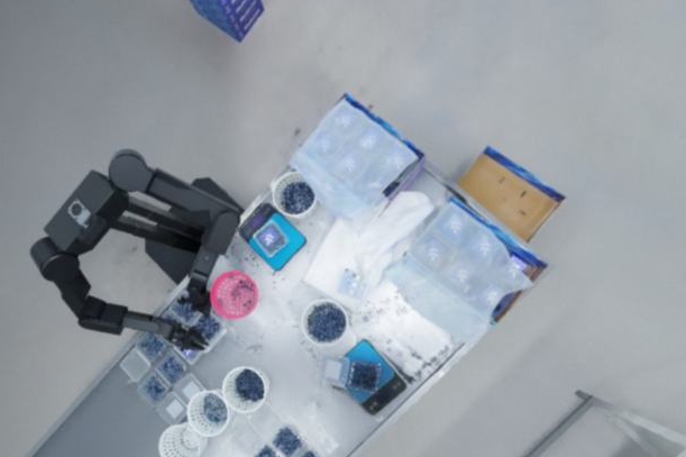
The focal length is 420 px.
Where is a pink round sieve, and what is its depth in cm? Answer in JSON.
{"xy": [229, 316], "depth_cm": 165.8}
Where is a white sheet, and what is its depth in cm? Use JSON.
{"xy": [381, 245], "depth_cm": 161.4}
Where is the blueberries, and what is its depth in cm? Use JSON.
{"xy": [323, 316], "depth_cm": 163.3}
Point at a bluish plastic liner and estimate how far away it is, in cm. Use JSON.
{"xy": [366, 145], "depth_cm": 155.0}
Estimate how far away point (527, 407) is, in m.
2.30
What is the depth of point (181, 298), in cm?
172.2
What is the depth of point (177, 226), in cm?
204.7
